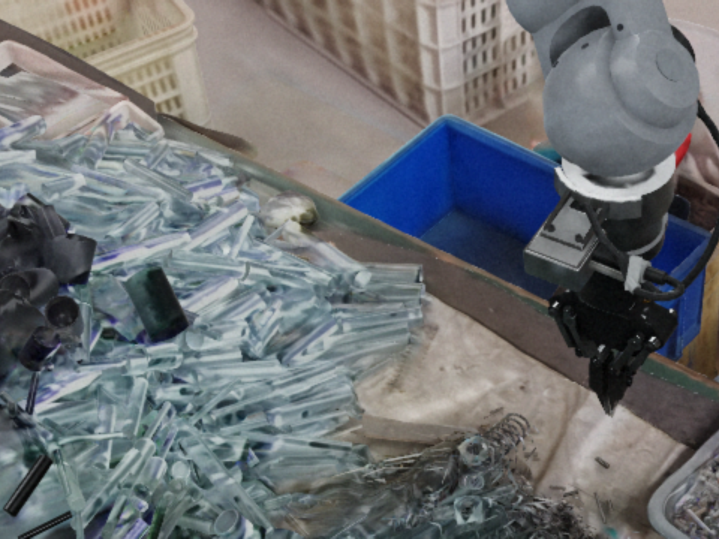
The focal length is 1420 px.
How much further from the lens than the surface at (598, 520) is the surface at (483, 189)?
a: 71.5 centimeters
b: 108.9 centimeters
Answer: a
distance from camera to the black cylinder at (159, 324)?
a: 212.3 centimeters
b: 400.6 centimeters
c: 112.5 centimeters
Answer: c
Need the closer of the surface at (529, 11) and the surface at (399, 274) to the camera.
a: the surface at (399, 274)
b: the surface at (529, 11)
Answer: b
Give me the range from the camera to the surface at (607, 452).
a: 65.1 centimeters
b: 114.6 centimeters
Answer: b
Compute the depth of the surface at (638, 361) in camera coordinates.
a: 102.5 centimeters
b: 169.9 centimeters
c: 61.8 centimeters
Answer: a
Can you tell how far the surface at (161, 274) is from the camera?
a: 177.9 centimeters
b: 73.6 centimeters
c: 114.4 centimeters
Answer: c
What is the true 3D distance from the surface at (529, 11) to the black cylinder at (159, 324)?
a: 39.4 centimeters
b: 18.8 centimeters
c: 82.8 centimeters
Answer: a
